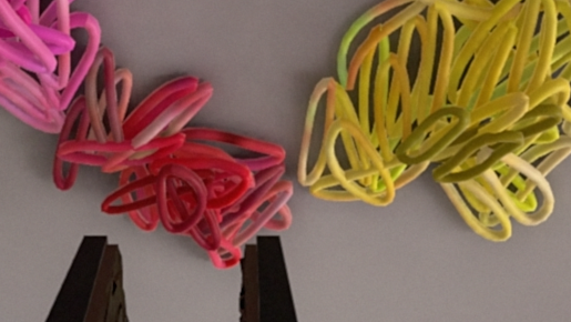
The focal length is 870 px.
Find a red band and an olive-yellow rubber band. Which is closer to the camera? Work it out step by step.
Red band: pixel (200, 207), depth ≈ 17.9 cm
Olive-yellow rubber band: pixel (464, 124), depth ≈ 15.3 cm
Depths: 15.3 < 17.9
Closer to the camera: olive-yellow rubber band
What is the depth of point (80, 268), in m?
0.140
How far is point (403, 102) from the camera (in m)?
0.162
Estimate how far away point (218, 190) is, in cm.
18.2
